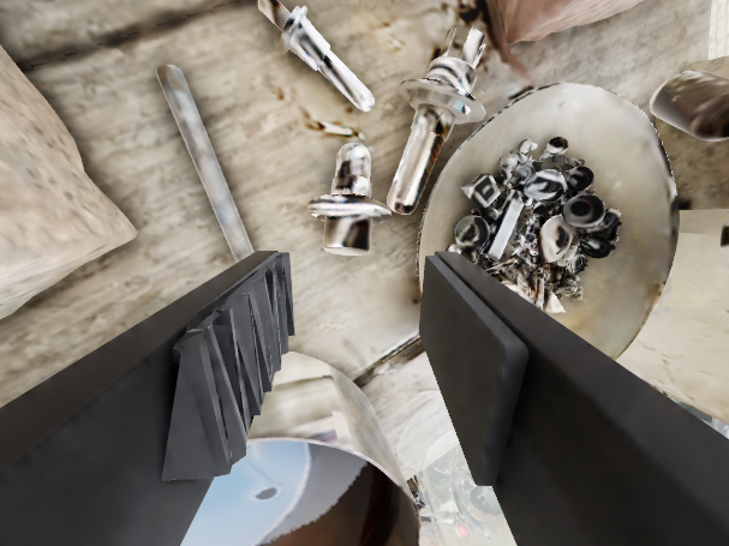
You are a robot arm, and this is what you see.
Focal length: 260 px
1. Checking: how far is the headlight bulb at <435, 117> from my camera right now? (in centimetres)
around 11.3 centimetres
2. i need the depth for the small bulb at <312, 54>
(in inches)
around 4.1 inches
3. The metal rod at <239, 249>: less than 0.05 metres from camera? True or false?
false
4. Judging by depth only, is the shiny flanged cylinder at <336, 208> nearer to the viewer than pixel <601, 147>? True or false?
true
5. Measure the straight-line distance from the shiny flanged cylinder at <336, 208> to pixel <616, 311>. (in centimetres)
around 23.6 centimetres
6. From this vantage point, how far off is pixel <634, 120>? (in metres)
around 0.153 metres
